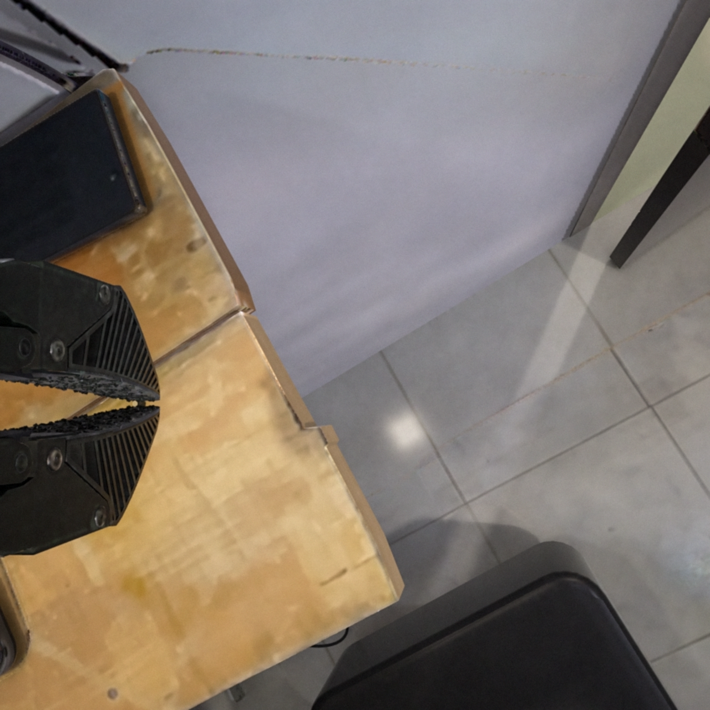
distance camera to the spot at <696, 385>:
1.23 metres
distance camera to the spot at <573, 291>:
1.31 metres
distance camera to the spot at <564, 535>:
1.26 metres
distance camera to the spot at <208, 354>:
0.26 metres
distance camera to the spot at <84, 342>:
0.14 metres
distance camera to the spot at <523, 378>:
1.31 metres
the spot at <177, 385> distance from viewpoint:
0.26 metres
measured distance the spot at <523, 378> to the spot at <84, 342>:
1.25 metres
